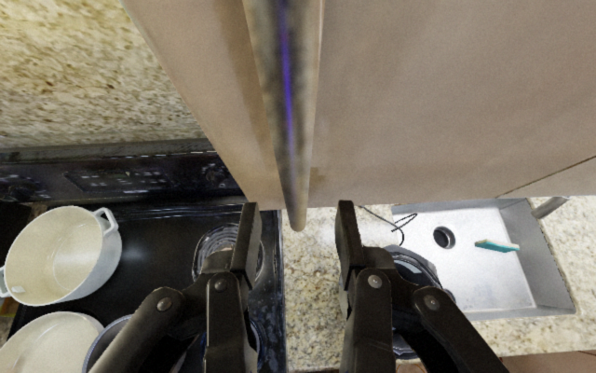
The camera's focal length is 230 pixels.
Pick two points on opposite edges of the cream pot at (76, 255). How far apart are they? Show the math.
Real size ≈ 26.3 cm
Edges: (60, 207), (60, 301)
Size in the image = 301 - 207 = 94 px
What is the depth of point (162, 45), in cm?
7.0
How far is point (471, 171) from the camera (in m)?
0.17
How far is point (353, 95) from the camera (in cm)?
9.3
